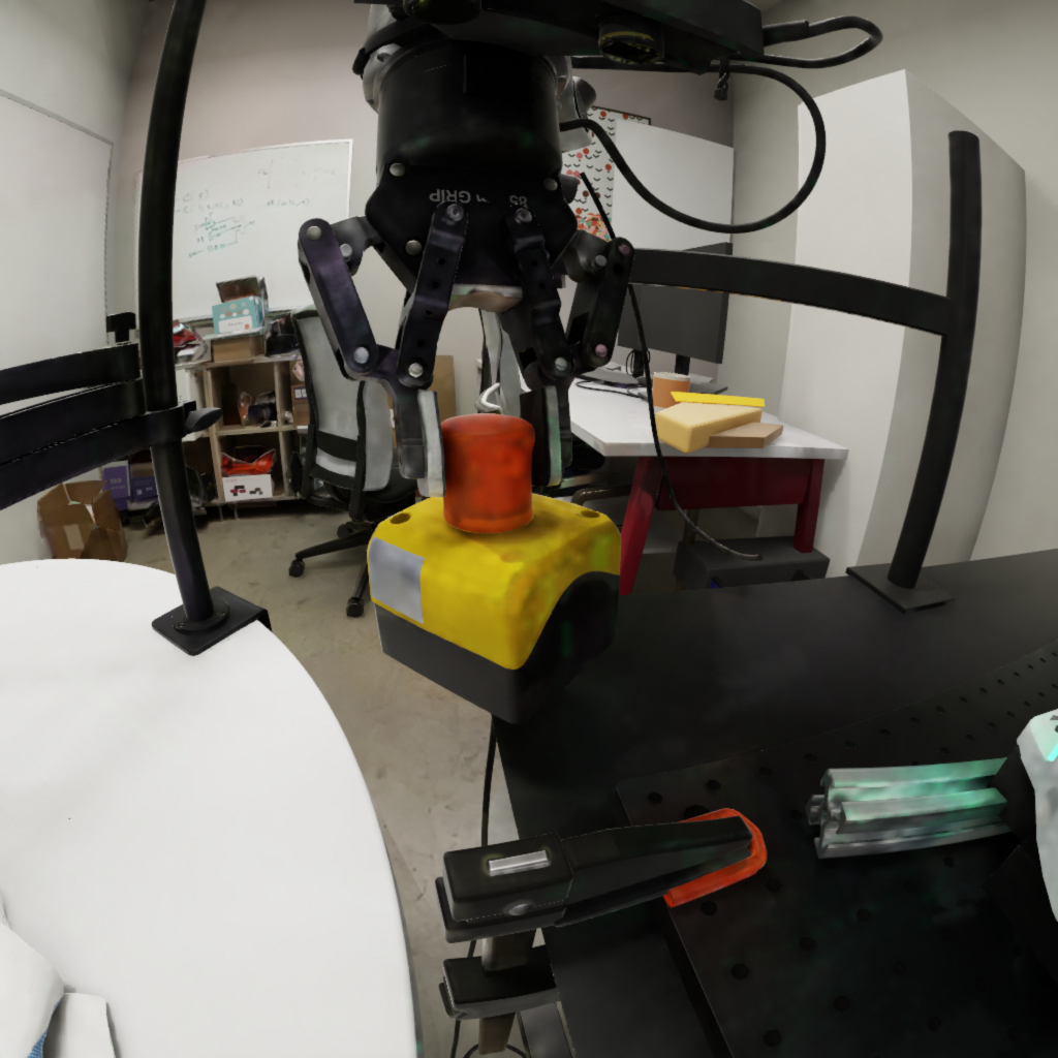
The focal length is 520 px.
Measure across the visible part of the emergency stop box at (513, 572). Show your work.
Actual size ≈ 10.4 cm
Endpoints: (408, 507), (615, 636)
Size in the image = √((615 - 408)² + (636 - 507)²) = 244 px
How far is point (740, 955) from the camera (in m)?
0.110
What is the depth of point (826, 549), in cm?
130.9
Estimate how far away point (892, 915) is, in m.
0.111
